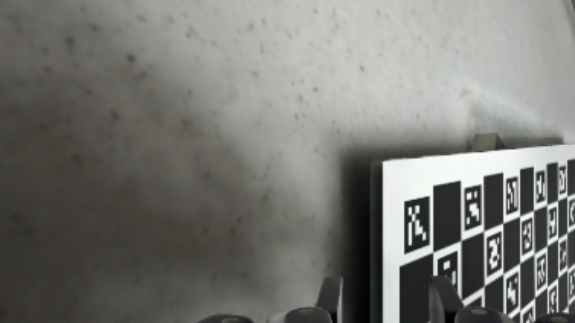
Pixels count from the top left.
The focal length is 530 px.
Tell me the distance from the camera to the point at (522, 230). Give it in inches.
13.0 inches.
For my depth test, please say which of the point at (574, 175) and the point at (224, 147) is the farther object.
The point at (574, 175).
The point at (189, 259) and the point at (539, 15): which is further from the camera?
The point at (539, 15).
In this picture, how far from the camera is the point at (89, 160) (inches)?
5.9 inches.
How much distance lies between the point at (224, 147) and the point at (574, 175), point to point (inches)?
14.3 inches.
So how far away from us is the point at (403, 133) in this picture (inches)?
10.6 inches.
